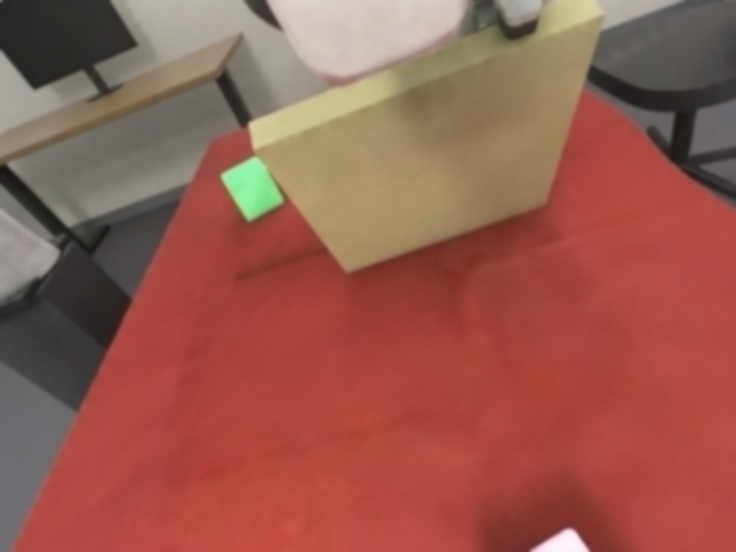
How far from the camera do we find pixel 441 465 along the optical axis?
0.872 ft

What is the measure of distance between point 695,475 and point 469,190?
0.230 meters

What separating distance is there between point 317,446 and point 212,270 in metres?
0.305

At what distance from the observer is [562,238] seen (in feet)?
1.228

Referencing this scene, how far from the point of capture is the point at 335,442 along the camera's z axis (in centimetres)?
30.1

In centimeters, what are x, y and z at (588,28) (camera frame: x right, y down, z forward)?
(11.8, -13.2, 22.5)

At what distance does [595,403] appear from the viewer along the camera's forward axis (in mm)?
263

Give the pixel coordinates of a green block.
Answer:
[254,190]

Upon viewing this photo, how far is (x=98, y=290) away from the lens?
28.06 inches

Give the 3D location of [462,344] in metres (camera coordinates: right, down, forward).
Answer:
(0.074, 0.053, 0.327)

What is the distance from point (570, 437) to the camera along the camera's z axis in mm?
253

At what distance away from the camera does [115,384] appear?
427mm

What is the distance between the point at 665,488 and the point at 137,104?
6.561 feet

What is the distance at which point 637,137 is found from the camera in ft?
1.464

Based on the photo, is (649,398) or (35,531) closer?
(649,398)

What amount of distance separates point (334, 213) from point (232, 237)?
299mm

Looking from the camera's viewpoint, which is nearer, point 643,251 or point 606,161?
point 643,251

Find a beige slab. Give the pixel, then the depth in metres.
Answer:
(453, 152), 0.292 metres

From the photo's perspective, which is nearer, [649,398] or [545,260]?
[649,398]
